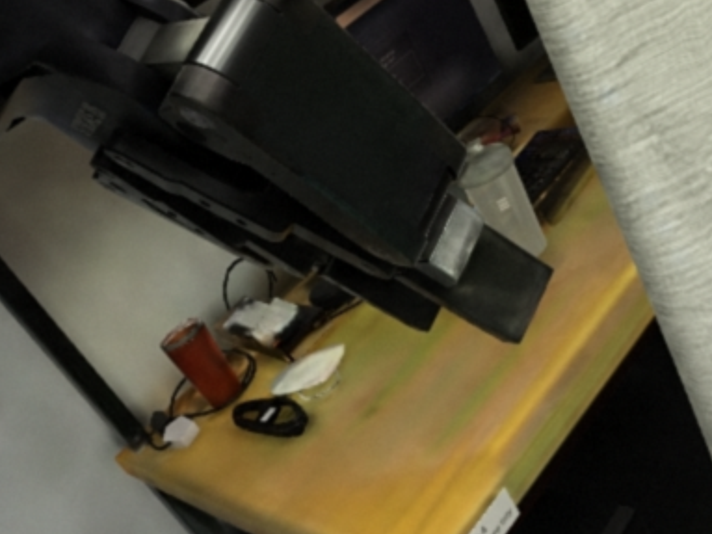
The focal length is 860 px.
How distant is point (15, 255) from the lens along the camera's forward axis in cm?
161.6

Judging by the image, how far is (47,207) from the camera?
1651mm

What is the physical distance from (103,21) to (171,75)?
1.7 cm

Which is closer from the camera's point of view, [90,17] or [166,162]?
[90,17]

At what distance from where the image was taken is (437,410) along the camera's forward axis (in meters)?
1.222

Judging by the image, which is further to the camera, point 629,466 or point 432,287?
point 629,466

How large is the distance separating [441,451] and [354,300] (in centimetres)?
57.5

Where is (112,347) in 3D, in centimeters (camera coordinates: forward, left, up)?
(172.6, 48.2, -16.0)

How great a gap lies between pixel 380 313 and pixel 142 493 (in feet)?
2.110

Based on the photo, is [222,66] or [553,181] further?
[553,181]

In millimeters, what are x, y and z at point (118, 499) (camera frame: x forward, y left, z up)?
(1733, 477, -468)

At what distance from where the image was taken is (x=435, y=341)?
1385 millimetres

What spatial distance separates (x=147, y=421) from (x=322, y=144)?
170.6 centimetres

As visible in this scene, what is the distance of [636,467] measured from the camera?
197.5 centimetres

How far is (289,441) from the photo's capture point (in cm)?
136.0

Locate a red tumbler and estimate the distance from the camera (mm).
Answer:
[190, 358], 1518 mm

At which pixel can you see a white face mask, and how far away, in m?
(305, 378), 1.473 m

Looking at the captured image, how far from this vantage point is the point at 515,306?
0.680 ft

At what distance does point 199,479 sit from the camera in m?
1.407
